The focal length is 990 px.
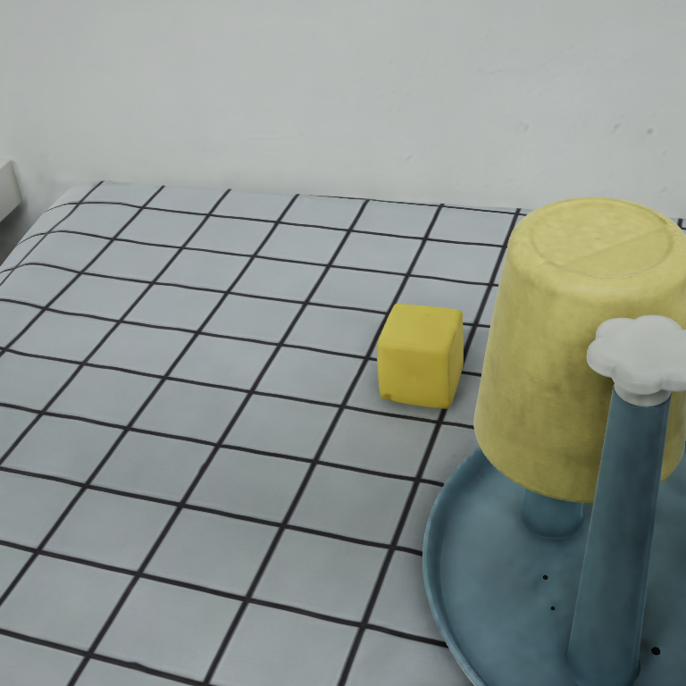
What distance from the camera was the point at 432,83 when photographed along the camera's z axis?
0.577 m

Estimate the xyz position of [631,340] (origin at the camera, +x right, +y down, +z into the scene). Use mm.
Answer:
(79, -1, 273)

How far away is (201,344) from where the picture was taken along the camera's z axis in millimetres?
518

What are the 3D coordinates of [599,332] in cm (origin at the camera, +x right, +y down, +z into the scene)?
(7.2, -0.3, 27.7)

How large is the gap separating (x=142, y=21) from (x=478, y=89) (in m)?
0.208

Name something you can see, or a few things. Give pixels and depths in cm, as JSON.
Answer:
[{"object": "yellow block", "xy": [421, 355], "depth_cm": 44.7}]

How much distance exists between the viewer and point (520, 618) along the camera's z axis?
0.362m

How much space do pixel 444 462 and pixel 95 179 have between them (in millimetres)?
367

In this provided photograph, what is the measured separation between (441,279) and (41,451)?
0.762ft

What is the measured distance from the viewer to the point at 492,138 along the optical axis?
58.8 centimetres

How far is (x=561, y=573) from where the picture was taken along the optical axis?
1.237 feet

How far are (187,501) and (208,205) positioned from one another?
0.263 m

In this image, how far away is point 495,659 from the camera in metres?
0.349

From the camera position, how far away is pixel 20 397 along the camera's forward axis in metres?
0.492

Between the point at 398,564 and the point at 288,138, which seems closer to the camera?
the point at 398,564

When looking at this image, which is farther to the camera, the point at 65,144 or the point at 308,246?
the point at 65,144

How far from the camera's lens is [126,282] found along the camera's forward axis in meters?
0.572
